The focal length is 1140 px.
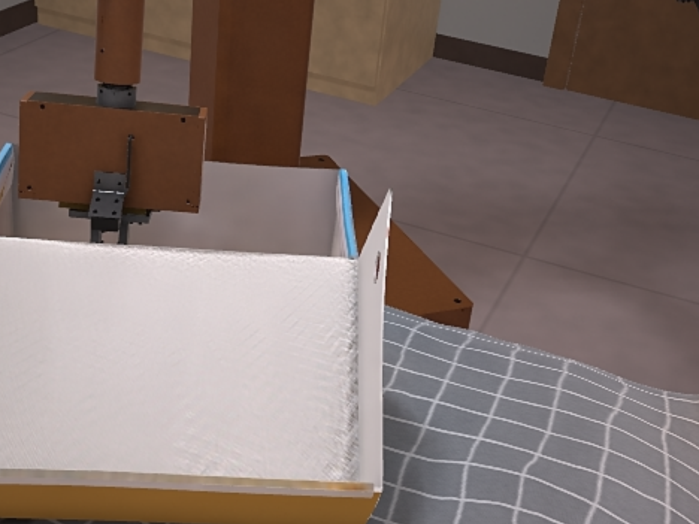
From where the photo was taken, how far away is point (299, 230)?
47.30 inches

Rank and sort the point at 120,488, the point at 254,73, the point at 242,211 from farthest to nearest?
the point at 254,73
the point at 242,211
the point at 120,488

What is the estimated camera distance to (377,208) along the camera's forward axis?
1962mm

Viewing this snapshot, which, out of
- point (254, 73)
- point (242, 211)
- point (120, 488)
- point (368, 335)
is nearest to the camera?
point (120, 488)

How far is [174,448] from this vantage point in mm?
871

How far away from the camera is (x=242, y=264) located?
0.952m

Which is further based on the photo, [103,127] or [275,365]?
[103,127]

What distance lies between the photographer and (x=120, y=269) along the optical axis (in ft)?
3.075

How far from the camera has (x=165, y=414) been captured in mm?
883

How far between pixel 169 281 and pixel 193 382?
0.303 feet

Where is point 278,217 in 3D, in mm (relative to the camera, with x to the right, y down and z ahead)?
(-74, -47, 1194)

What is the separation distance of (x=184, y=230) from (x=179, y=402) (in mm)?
340

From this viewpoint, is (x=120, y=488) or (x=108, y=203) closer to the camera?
(x=120, y=488)

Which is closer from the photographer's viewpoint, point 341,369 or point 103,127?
point 341,369

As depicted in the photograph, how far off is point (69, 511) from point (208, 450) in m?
0.115

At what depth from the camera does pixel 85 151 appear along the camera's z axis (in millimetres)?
983

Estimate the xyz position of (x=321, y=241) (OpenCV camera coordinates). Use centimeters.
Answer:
(-2.9, -2.2, 120.8)

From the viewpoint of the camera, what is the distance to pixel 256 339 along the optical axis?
0.921 m

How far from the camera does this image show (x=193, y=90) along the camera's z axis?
5.548 ft

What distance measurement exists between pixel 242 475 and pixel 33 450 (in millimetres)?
159

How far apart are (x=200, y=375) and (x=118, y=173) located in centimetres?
20.6

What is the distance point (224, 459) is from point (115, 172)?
0.920 ft

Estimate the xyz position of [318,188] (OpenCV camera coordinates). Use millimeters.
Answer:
(-32, -76, 1182)
